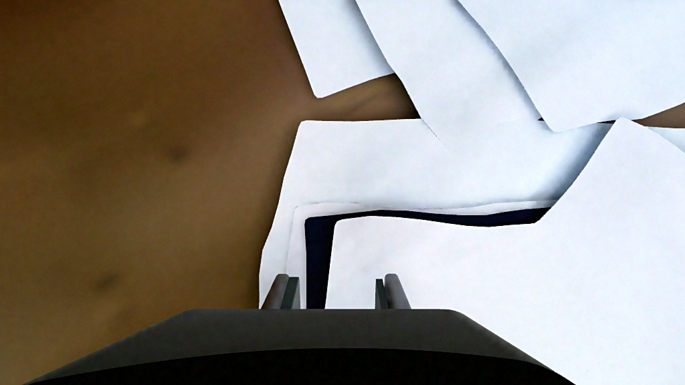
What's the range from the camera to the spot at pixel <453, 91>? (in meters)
about 0.143 m

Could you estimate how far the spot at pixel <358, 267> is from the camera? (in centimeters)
about 13.2 cm

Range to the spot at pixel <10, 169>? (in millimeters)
about 123 mm

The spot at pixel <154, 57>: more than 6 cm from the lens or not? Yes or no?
yes

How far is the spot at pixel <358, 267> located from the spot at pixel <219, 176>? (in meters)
about 0.064 m

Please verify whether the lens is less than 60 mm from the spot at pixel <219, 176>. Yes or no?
no

